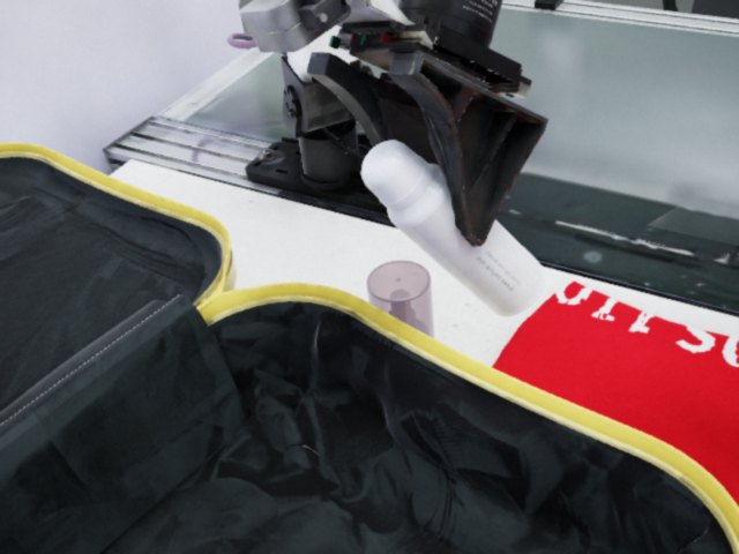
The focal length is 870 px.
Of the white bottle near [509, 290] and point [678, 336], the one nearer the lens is the white bottle near [509, 290].
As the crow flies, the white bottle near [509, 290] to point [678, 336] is 10 inches.
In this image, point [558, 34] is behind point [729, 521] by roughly 29 inches.
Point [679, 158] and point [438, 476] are 20 inches apart.
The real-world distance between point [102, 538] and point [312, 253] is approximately 15 inches.
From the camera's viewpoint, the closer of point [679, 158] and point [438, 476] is point [438, 476].
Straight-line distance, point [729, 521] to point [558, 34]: 34 inches.
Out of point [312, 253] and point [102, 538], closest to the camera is point [102, 538].
